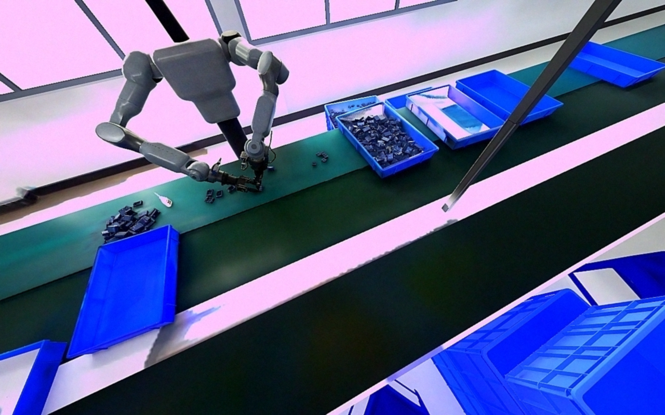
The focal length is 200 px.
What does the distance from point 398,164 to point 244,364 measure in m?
1.12

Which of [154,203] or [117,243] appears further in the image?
[154,203]

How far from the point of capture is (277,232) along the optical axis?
101.4cm

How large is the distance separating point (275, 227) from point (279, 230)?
0.03m

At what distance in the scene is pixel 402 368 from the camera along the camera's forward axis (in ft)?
2.25

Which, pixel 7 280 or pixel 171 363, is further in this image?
pixel 7 280

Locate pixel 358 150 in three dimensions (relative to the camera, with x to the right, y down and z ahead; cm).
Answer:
(16.8, -36.7, 127.4)

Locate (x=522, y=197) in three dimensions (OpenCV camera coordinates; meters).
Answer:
(0.985, -0.053, 1.032)

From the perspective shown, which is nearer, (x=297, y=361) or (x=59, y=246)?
(x=297, y=361)

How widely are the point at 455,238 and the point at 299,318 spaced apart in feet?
2.55

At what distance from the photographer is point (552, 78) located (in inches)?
19.13

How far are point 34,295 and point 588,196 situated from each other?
270.4 cm

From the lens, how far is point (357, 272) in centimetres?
87.0

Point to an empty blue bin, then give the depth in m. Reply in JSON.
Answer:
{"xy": [142, 265], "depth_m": 0.942}

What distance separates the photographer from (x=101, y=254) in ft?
3.00

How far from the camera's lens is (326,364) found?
0.70 metres

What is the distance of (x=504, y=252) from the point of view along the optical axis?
881 mm

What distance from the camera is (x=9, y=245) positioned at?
1.05m
